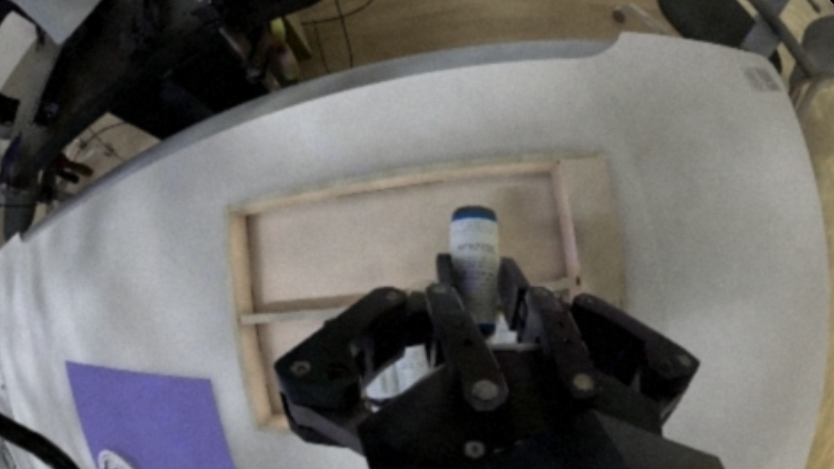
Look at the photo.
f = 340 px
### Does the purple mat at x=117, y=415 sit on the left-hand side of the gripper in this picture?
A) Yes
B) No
A

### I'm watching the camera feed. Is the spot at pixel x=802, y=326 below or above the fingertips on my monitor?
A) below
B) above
A

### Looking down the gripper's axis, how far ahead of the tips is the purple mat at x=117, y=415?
6 mm

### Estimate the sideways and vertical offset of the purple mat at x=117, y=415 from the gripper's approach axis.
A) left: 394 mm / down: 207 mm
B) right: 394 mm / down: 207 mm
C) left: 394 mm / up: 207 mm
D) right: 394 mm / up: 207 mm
A

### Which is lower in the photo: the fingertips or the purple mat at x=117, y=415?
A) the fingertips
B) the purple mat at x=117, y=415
B

